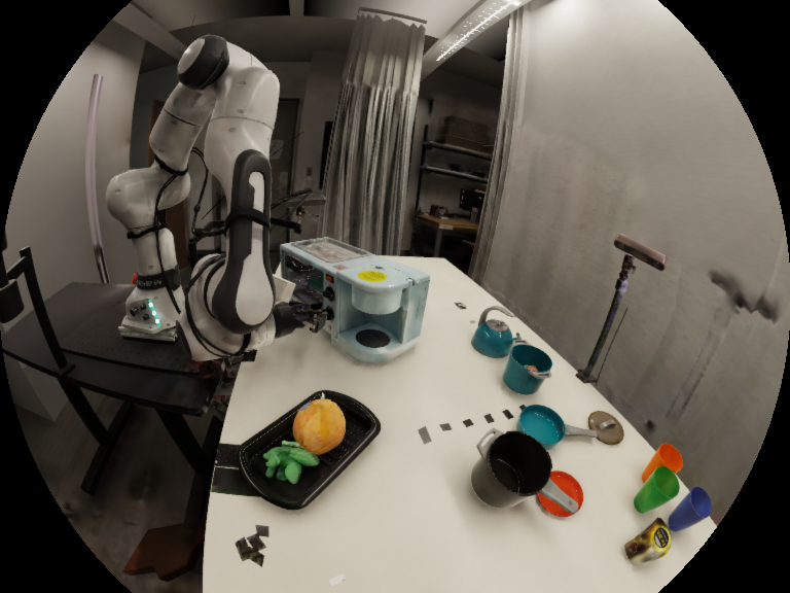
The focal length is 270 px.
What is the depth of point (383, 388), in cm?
57.2
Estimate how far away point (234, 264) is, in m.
0.304
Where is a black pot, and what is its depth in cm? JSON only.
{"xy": [500, 460], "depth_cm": 39.9}
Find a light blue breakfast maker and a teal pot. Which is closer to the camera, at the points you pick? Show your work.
Light blue breakfast maker: at (381, 319), depth ≈ 72.5 cm
Teal pot: at (530, 382), depth ≈ 55.4 cm
Compare the depths: 55.4 < 72.5
Closer to the camera: teal pot
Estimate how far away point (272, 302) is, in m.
0.359
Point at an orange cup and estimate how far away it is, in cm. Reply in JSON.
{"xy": [655, 459], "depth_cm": 29.1}
